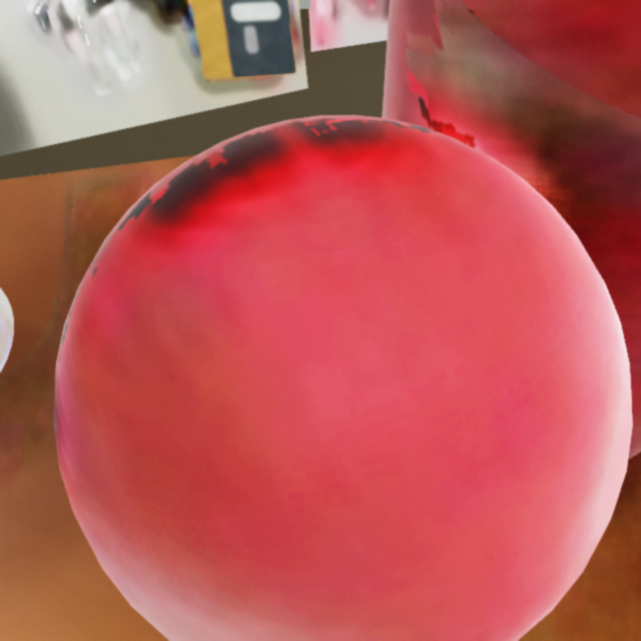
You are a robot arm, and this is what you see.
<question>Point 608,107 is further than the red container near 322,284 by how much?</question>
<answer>2.7cm</answer>
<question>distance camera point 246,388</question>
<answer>5.5cm</answer>
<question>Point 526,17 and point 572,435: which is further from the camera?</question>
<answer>Point 526,17</answer>
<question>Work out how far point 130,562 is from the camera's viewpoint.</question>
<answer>6.3cm</answer>
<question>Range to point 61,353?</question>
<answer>7.2cm</answer>
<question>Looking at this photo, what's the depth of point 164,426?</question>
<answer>5.7cm</answer>
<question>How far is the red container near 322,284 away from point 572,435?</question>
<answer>2.7cm</answer>
